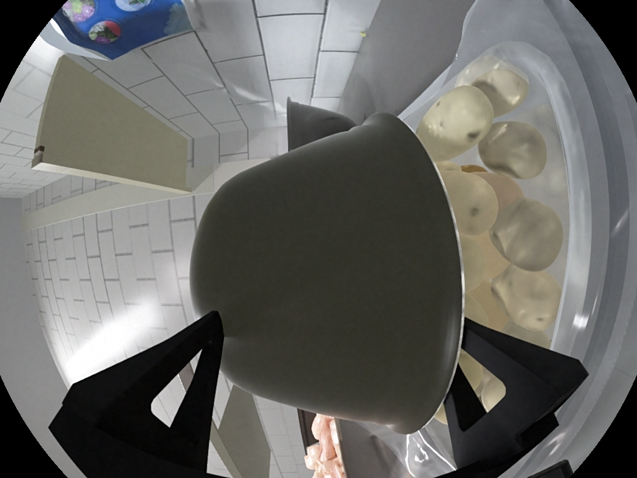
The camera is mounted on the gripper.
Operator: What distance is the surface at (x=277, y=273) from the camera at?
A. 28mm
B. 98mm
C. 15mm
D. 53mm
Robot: B
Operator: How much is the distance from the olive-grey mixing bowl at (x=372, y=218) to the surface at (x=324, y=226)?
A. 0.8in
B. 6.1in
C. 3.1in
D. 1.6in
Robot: A
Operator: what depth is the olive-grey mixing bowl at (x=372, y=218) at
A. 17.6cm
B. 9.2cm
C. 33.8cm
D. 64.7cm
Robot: B
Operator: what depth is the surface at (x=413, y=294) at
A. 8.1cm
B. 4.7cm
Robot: A
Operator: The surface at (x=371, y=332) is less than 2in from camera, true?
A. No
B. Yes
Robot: A
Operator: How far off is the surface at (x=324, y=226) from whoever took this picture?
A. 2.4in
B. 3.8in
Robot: B
